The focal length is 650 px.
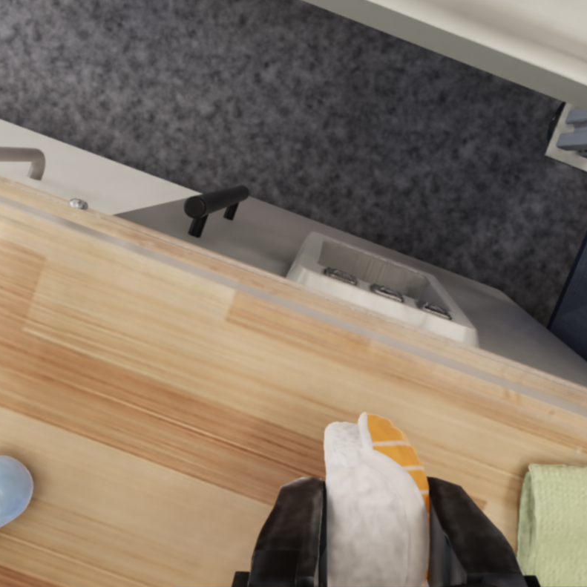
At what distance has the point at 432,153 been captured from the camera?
2.414 feet

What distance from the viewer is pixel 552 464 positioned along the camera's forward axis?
242 mm

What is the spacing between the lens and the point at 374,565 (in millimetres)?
185

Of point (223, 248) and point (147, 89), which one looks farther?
point (147, 89)

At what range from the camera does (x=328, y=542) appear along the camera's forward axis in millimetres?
188

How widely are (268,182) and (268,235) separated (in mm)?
269

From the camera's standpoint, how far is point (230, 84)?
738 millimetres

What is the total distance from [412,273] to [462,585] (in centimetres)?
38.3

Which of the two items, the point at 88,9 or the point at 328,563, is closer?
the point at 328,563

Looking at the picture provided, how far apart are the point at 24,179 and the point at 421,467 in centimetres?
38.5

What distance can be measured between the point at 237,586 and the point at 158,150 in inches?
26.10

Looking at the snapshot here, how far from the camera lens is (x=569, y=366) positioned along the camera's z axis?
0.427 meters

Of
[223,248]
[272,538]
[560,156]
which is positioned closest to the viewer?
[272,538]

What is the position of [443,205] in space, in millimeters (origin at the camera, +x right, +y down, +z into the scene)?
(176, -103, 747)

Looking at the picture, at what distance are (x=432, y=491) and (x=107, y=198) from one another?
0.397m

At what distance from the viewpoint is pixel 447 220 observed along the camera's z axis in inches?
29.53

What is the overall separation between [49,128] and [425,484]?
70.8 centimetres

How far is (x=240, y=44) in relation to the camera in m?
0.727

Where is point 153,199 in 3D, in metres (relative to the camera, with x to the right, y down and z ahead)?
(-0.124, -0.085, 0.583)

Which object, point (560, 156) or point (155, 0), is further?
point (155, 0)

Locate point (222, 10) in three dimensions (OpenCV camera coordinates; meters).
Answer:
(-0.082, -0.324, 0.721)

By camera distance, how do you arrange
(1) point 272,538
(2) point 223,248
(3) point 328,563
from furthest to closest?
(2) point 223,248 > (3) point 328,563 > (1) point 272,538

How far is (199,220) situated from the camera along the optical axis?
0.392 metres
